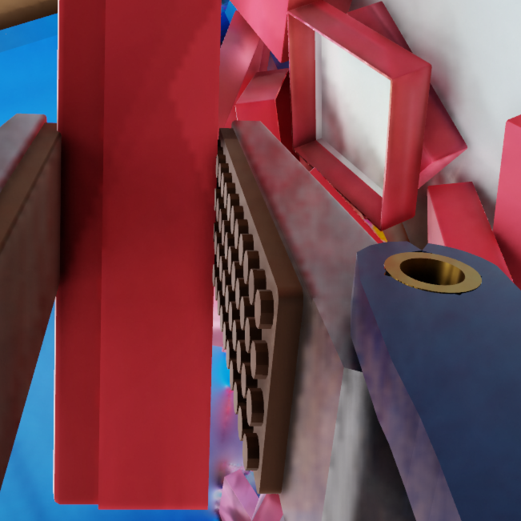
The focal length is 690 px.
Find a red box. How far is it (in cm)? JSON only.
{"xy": [157, 52], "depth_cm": 9.3}
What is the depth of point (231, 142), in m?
0.093
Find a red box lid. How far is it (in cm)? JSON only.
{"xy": [359, 69], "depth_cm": 35.6}
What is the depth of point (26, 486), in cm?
79.6
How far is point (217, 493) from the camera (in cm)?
83.9
